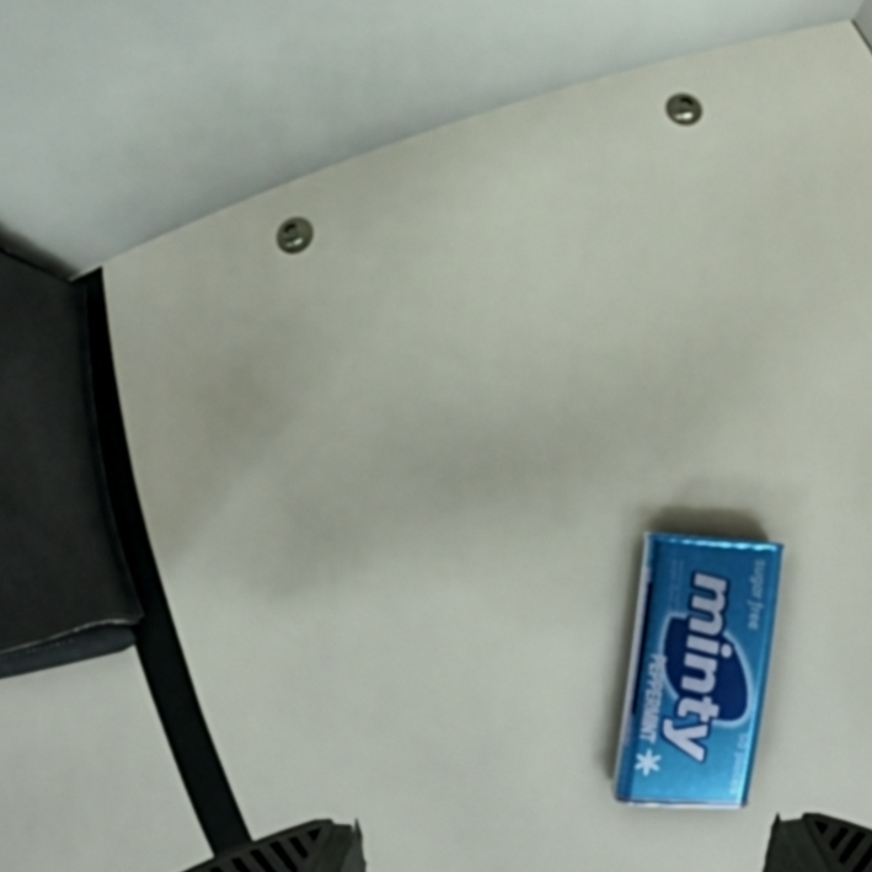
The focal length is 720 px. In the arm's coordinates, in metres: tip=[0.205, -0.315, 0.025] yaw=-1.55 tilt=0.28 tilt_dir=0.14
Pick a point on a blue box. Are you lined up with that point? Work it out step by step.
Blue box: pixel (723, 665)
Going straight down, the gripper lands at: (562, 745)
Gap right in the picture ≈ 0.044 m
Gap up in the picture ≈ 0.027 m
Picture right, in the arm's axes = (cos(yaw), sin(yaw)) = (cos(-1.55), sin(-1.55)) = (0.021, -1.000)
Picture up, in the arm's axes = (-sin(yaw), cos(yaw)) = (1.000, 0.021)
Move = gap right × picture right + gap up × picture up = 0.044 × (0.021, -1.000) + 0.027 × (1.000, 0.021) = (0.028, -0.043) m
Goal = tip + move = (0.205, -0.315) + (0.028, -0.043) = (0.233, -0.358) m
Length of the move = √(0.028² + (-0.043)²) = 0.051 m
Lined up (within 0.02 m)? 0.051 ≥ 0.02, so no
